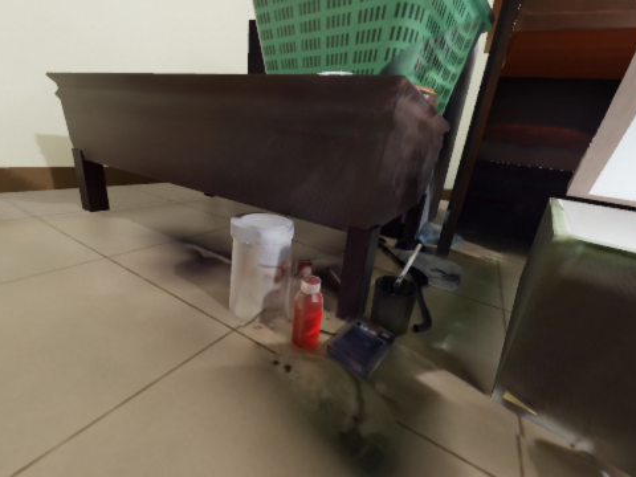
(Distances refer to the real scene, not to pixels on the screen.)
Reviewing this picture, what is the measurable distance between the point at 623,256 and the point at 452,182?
1969 millimetres

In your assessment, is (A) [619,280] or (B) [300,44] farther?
(B) [300,44]

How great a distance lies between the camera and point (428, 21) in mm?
530

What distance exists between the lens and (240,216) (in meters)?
0.496

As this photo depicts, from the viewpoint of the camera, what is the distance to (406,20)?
0.507 meters

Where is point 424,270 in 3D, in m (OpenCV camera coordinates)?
(0.299, 0.093, 0.753)

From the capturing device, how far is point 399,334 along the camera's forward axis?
49.0 centimetres

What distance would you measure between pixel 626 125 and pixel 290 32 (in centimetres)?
72.2

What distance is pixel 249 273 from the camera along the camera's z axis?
46.4cm

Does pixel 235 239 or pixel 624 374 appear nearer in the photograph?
pixel 624 374

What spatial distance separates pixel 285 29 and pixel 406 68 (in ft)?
1.099

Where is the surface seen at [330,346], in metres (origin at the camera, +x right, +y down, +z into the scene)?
(0.019, 0.170, 0.424)

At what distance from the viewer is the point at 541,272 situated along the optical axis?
12.31 inches

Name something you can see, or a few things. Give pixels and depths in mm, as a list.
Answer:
- red bottle [308,305]: 407 mm
- dark blue square box [359,345]: 432 mm
- white plastic jar [251,245]: 448 mm
- dark cylindrical container [388,312]: 474 mm

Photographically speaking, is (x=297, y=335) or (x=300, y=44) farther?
(x=300, y=44)

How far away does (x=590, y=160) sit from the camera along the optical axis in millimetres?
564

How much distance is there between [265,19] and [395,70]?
40.0 centimetres

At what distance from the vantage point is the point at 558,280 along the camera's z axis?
0.996 feet
